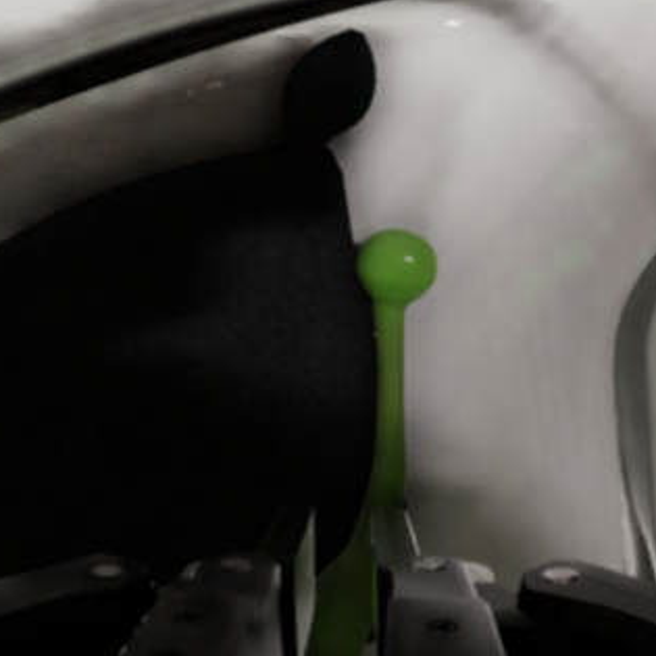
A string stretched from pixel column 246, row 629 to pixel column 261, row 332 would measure 9.7 centimetres.
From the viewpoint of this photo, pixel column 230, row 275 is 15.9 centimetres away.
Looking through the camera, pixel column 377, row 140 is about 15.0 centimetres away.
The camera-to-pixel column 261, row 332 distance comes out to 16.3 centimetres.
